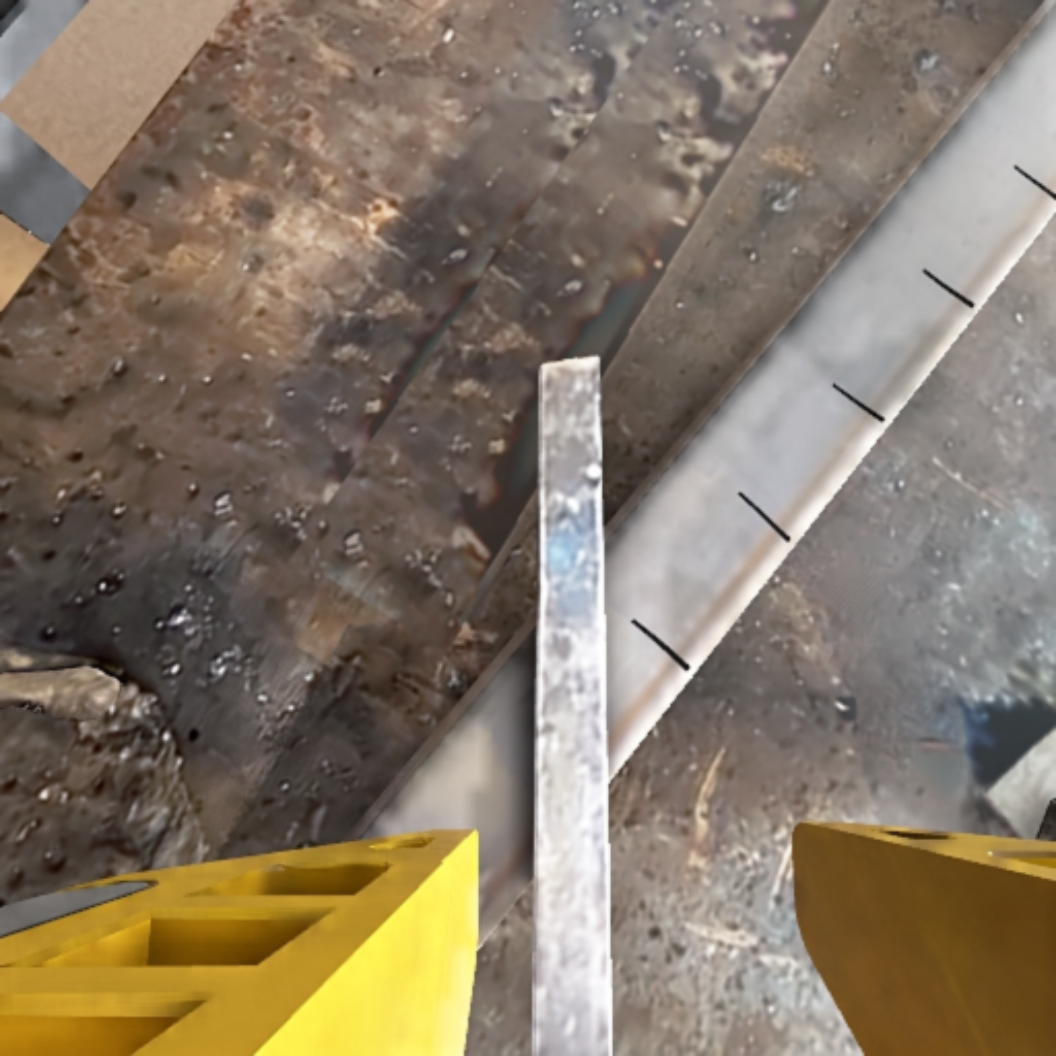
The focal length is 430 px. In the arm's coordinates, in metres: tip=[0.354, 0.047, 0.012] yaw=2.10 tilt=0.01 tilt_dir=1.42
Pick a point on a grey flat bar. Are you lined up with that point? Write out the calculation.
Grey flat bar: at (580, 698)
Spot straight below the gripper: (576, 715)
Gap right in the picture ~ 0.002 m
Gap up in the picture ~ 0.005 m
Picture right, in the arm's axes = (cos(yaw), sin(yaw)) = (cos(2.10), sin(2.10)) = (-0.505, 0.863)
Picture up, in the arm's axes = (-sin(yaw), cos(yaw)) = (-0.863, -0.505)
Move = gap right * picture right + gap up * picture up = 0.002 * (-0.505, 0.863) + 0.005 * (-0.863, -0.505) = (-0.005, -0.001) m
Goal = tip + move = (0.354, 0.047) + (-0.005, -0.001) = (0.349, 0.046) m
Length of the move = sqrt((-0.005)**2 + (-0.001)**2) = 0.005 m
Lined up (within 0.02 m)? 0.005 < 0.02, so yes
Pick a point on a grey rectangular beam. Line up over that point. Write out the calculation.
Grey rectangular beam: at (768, 427)
Spot straight below the gripper: (576, 715)
Gap right in the picture ~ 0.065 m
Gap up in the picture ~ 0.087 m
Picture right, in the arm's axes = (cos(yaw), sin(yaw)) = (cos(2.10), sin(2.10)) = (-0.505, 0.863)
Picture up, in the arm's axes = (-sin(yaw), cos(yaw)) = (-0.863, -0.505)
Move = gap right * picture right + gap up * picture up = 0.065 * (-0.505, 0.863) + 0.087 * (-0.863, -0.505) = (-0.108, 0.012) m
Goal = tip + move = (0.354, 0.047) + (-0.108, 0.012) = (0.246, 0.059) m
Length of the move = sqrt((-0.108)**2 + 0.012**2) = 0.109 m
Lined up already (within 0.02 m)? 0.109 >= 0.02, so no
